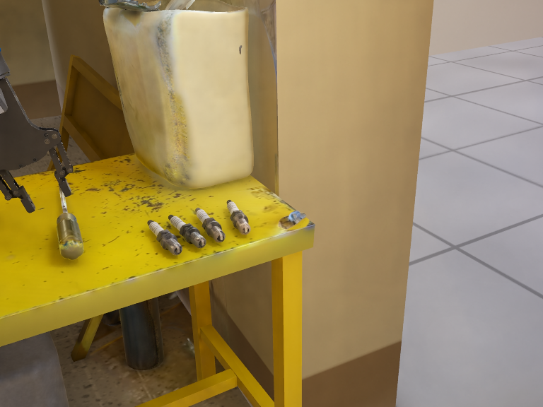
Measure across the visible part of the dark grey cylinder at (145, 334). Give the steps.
Actual size ≈ 8.5 cm
Opposite edges: (123, 337), (161, 332)
Size in pixels = √((161 - 123)² + (337 - 332)²) = 38 px
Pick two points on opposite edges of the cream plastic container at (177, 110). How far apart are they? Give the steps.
Actual size ≈ 24.6 cm
Opposite edges: (175, 9), (182, 187)
Size in pixels = √((182 - 175)² + (187 - 9)²) = 178 px
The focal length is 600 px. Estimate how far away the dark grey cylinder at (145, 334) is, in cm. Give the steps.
Distance = focal length × actual size / size in pixels = 600 × 8.5 / 38 = 134.2 cm
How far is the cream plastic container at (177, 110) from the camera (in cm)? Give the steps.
Distance = focal length × actual size / size in pixels = 600 × 24.6 / 178 = 82.9 cm
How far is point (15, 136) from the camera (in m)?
0.675
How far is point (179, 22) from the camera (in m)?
0.771
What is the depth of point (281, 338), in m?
0.850
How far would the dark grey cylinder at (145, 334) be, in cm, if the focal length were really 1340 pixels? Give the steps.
Distance = focal length × actual size / size in pixels = 1340 × 8.5 / 38 = 299.7 cm
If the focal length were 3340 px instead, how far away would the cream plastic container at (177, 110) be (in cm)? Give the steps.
Distance = focal length × actual size / size in pixels = 3340 × 24.6 / 178 = 461.6 cm
